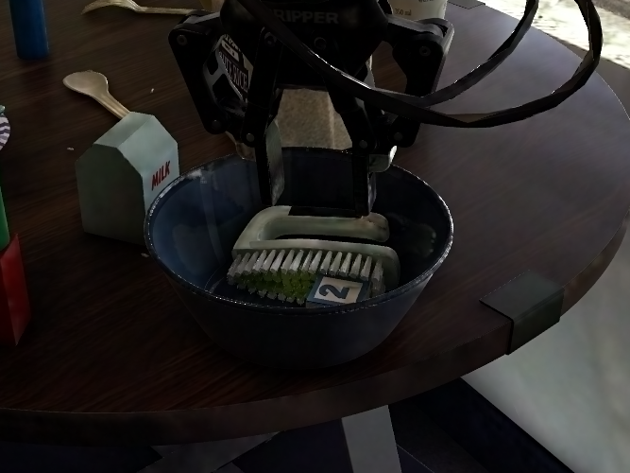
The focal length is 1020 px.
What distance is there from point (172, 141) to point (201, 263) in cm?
9.9

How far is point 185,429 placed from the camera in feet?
1.825

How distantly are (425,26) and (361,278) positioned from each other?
16.4cm

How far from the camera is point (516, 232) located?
0.702 meters

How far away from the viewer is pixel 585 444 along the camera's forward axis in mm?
1723

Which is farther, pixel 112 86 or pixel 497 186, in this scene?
pixel 112 86

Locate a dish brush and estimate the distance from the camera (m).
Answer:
[290, 259], 0.611 m

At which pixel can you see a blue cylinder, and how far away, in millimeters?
[31,9], 916 millimeters

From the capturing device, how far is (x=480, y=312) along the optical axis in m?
0.626

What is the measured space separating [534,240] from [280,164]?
0.217 meters

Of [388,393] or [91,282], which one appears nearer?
[388,393]

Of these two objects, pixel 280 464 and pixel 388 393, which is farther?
pixel 280 464

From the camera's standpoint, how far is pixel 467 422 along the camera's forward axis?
1989 mm

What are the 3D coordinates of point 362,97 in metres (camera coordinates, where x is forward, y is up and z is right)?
(0.373, 0.050, 0.017)

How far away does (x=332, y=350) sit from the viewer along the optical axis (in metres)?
0.555

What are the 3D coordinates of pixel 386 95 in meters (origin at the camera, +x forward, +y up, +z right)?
(0.379, 0.052, 0.026)

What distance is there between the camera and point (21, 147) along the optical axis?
0.798 metres

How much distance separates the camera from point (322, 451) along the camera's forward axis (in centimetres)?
111.4

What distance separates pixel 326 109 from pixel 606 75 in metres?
0.800

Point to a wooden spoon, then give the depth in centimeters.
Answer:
(89, 87), 88.7 centimeters

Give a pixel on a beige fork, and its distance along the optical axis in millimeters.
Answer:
(124,3), 1032 millimeters
